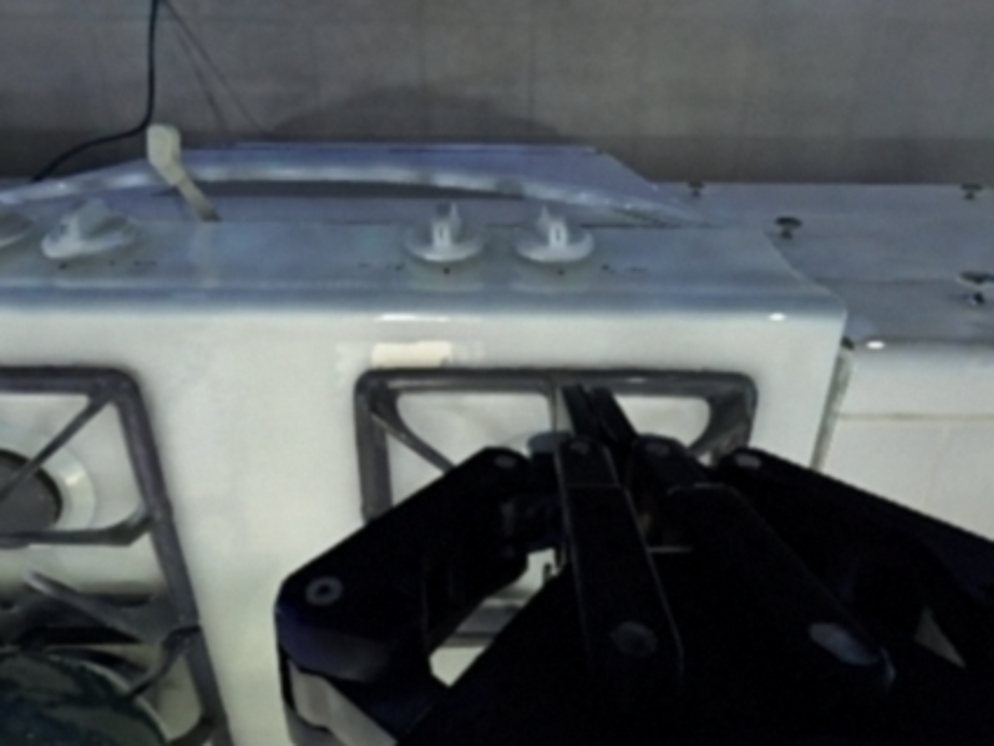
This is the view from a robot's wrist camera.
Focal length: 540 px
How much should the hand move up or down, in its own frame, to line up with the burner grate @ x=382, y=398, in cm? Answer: down: 6.5 centimeters
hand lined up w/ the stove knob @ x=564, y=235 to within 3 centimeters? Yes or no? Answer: no
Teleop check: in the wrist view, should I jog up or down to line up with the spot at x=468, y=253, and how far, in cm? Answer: up: 2.0 centimeters
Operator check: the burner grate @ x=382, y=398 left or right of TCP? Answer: left
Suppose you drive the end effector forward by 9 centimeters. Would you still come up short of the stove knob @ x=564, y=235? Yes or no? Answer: yes
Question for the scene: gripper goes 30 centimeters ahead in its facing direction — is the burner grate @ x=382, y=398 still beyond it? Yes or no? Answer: no
